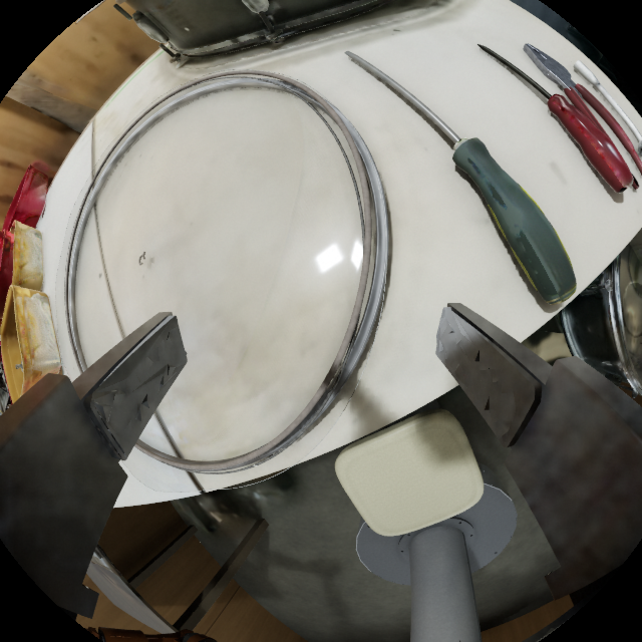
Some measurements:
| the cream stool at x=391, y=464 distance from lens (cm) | 50.9 |
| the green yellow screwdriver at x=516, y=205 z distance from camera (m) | 0.114 |
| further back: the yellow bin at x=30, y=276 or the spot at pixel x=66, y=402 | yellow bin at x=30, y=276 |
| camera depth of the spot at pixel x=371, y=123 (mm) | 161 |
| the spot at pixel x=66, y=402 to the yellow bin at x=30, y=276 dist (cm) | 54.6 |
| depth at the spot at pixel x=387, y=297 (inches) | 6.4 |
